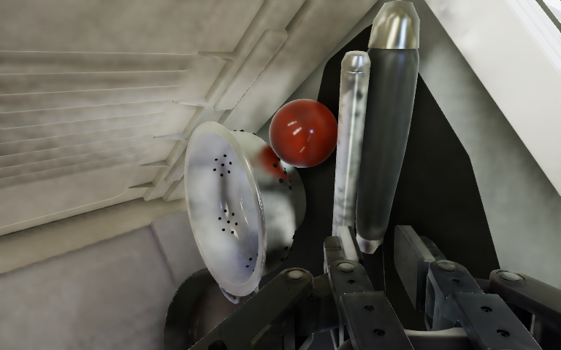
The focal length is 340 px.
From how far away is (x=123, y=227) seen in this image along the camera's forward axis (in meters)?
0.282

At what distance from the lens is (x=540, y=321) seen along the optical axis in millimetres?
98

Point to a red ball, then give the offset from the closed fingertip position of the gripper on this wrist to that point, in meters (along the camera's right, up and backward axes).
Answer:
[307,133], offset (-0.030, 0.056, -0.006)

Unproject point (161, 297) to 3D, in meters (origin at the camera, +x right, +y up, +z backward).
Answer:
(-0.097, -0.100, -0.276)

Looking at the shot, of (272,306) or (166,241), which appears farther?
(166,241)

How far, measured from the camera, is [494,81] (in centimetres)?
10.5

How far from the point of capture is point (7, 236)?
23.7 cm

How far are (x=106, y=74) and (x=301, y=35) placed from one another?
0.292 ft

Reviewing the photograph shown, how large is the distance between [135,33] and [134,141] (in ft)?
0.293

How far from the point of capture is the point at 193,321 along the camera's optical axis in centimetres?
25.7

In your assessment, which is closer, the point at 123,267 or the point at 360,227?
the point at 360,227

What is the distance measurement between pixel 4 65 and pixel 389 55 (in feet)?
0.441

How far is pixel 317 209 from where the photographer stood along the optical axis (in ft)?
0.732

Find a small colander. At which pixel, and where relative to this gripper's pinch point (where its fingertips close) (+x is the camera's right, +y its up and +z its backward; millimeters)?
[231, 233], offset (-79, -7, -77)

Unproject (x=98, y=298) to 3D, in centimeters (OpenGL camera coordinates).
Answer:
(-13.4, -9.1, -25.1)

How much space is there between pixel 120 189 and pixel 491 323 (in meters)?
0.243

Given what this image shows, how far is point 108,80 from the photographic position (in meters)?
0.145

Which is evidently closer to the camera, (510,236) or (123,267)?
(510,236)

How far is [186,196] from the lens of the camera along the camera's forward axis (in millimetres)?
238
